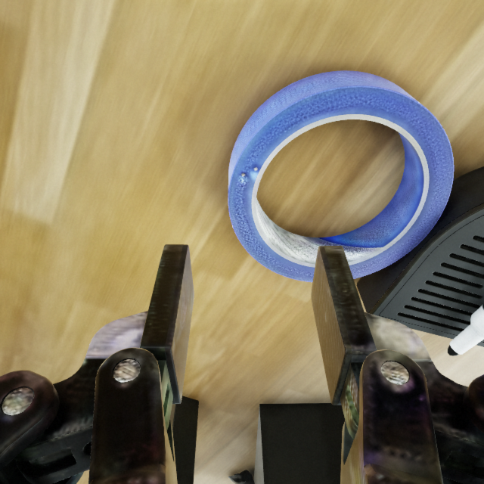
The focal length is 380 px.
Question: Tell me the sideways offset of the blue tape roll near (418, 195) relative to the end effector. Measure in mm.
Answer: 80 millimetres to the right

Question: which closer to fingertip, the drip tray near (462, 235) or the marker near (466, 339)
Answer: the drip tray

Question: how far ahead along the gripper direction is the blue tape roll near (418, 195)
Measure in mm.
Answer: about 68 millimetres

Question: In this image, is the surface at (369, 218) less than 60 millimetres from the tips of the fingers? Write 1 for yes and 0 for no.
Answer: 0

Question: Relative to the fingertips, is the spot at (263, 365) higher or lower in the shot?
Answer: lower

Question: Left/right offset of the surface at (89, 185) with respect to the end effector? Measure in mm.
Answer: 82 millimetres to the left

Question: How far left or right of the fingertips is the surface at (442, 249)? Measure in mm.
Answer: 95 millimetres to the right

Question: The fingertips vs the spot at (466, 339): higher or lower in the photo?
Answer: higher

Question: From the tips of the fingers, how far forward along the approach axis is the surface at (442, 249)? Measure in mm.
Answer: about 59 millimetres

